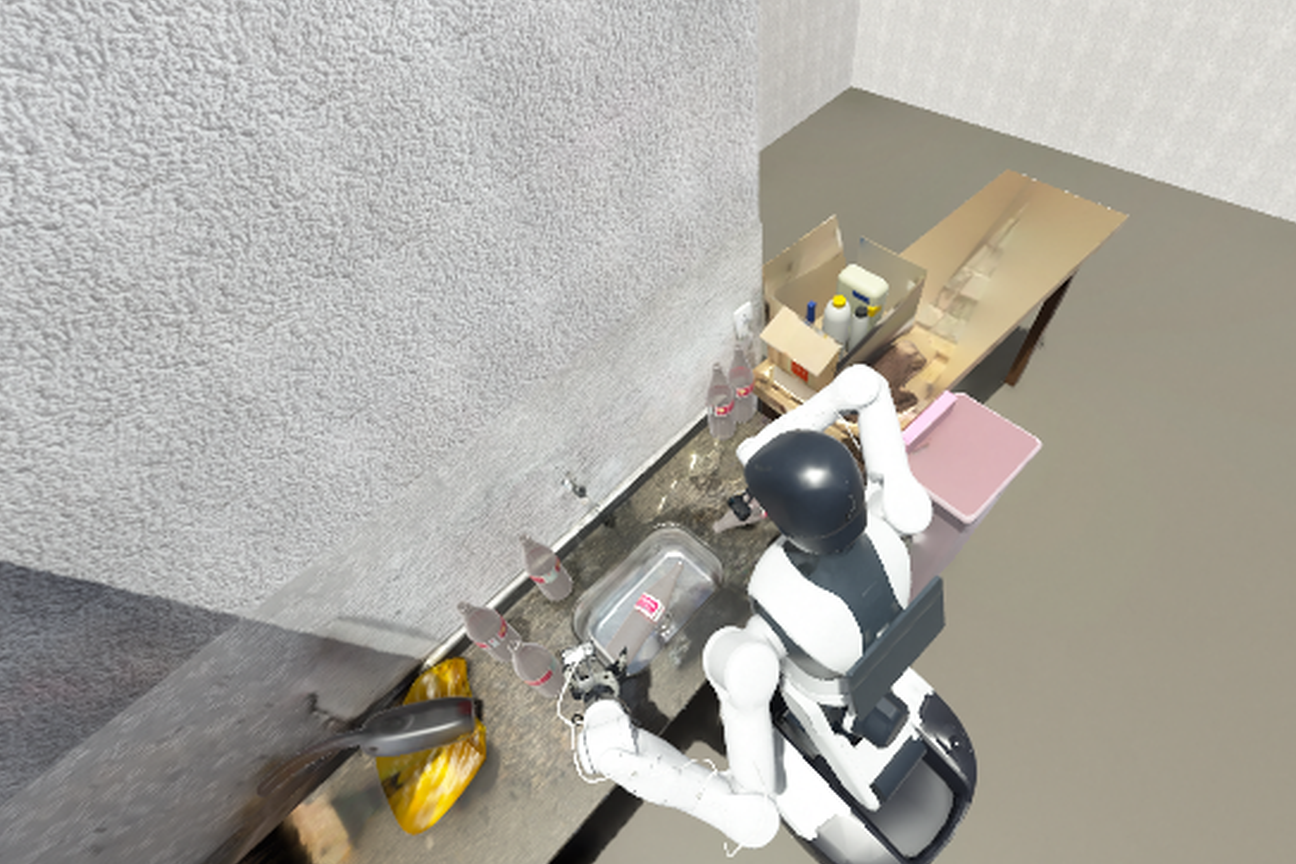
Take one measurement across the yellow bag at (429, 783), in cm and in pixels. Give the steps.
Real size ≈ 22.7 cm
Edges: (387, 799), (483, 763)
Size in pixels = √((483 − 387)² + (799 − 763)²) = 103 px
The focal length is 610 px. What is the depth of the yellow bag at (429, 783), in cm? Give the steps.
Distance from the camera = focal length × real size / size in pixels = 610 × 22.7 / 103 = 134.4 cm
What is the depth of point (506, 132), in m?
0.976
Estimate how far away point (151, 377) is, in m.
0.795
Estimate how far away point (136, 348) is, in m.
0.767
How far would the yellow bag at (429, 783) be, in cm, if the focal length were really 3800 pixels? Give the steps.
Distance from the camera = focal length × real size / size in pixels = 3800 × 22.7 / 103 = 837.5 cm
